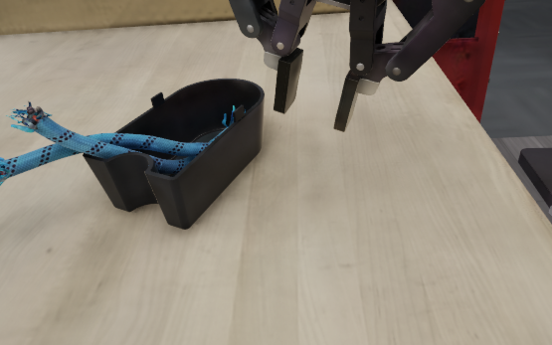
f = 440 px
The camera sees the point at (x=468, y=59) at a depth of 1.523 m.
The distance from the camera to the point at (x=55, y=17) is 0.861 m.
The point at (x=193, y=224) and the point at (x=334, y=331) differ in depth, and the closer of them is the point at (x=334, y=331).
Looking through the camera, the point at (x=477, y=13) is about 1.427 m away.
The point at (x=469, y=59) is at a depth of 1.523 m.
